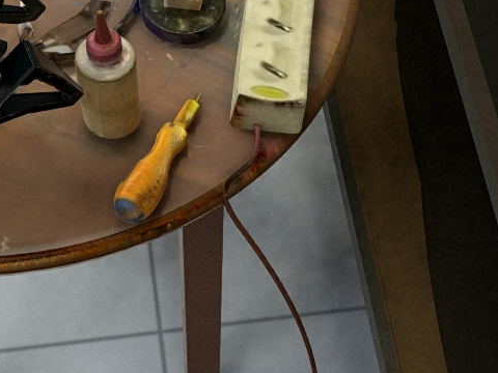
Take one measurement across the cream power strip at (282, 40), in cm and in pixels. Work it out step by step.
True size ≈ 5.5 cm
Edges: (239, 36), (311, 43)
Size in the image = √((311 − 239)² + (43 − 36)²) = 72 px
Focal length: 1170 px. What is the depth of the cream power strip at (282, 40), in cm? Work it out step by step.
Depth = focal length × true size ÷ size in the image = 1170 × 5.5 ÷ 72 = 89.4 cm
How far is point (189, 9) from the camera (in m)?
0.931
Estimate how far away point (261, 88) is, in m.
0.859
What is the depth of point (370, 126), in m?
1.321
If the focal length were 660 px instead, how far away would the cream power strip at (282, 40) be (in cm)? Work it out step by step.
Depth = focal length × true size ÷ size in the image = 660 × 5.5 ÷ 72 = 50.4 cm
